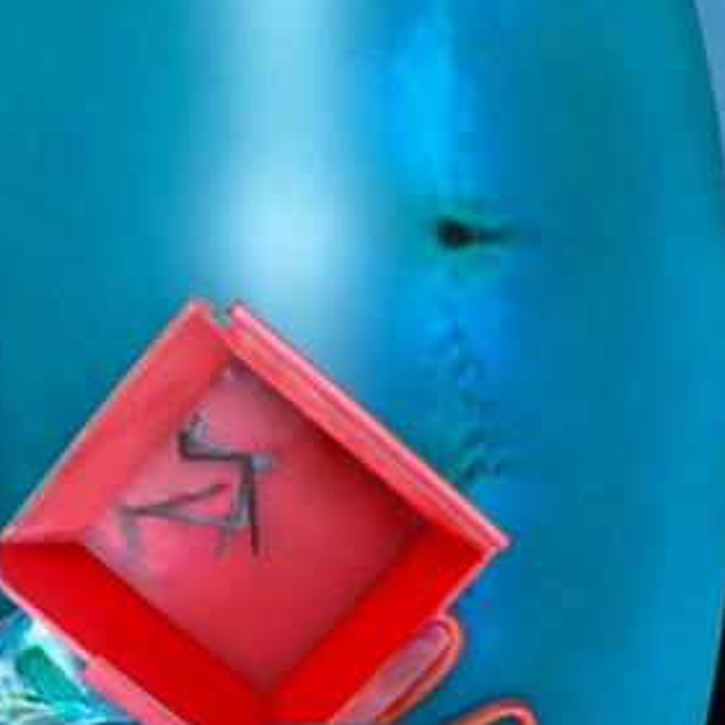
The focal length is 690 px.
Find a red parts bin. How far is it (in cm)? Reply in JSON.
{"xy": [117, 581], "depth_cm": 26.4}
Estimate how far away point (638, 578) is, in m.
0.28
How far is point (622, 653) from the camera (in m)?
0.28
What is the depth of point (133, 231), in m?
0.27
